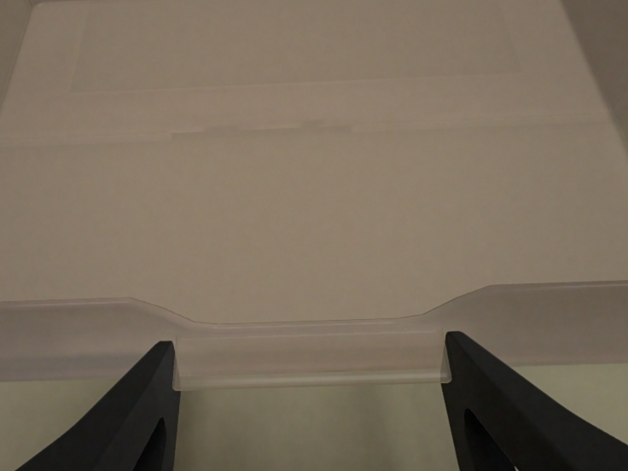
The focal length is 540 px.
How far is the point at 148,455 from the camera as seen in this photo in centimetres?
9.9

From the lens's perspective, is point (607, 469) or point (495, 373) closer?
point (607, 469)

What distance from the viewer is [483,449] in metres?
0.10

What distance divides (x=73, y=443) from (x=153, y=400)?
21mm

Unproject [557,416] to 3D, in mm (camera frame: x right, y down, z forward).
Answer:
(34, 25, 79)

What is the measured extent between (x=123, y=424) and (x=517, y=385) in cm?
6.1

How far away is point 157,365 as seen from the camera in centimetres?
9.7

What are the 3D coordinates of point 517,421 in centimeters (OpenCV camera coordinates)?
(2.9, 2.7, 8.2)

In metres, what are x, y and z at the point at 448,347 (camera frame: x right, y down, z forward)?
(0.027, 0.022, 0.112)

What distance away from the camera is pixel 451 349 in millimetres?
110

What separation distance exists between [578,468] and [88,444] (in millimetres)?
62

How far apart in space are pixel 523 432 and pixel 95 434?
6.0 centimetres

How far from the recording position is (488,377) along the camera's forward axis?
0.09 metres

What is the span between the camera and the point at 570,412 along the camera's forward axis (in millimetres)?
81

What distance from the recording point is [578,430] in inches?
2.99

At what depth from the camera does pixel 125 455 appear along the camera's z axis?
3.13 inches

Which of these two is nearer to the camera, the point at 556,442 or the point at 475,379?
the point at 556,442

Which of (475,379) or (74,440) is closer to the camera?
(74,440)

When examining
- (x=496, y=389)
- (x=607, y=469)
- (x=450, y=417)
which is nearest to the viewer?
(x=607, y=469)

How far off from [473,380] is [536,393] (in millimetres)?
13

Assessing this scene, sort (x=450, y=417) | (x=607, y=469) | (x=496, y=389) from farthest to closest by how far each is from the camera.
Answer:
1. (x=450, y=417)
2. (x=496, y=389)
3. (x=607, y=469)

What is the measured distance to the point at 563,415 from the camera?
0.08 metres

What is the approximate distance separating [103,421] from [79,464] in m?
0.01
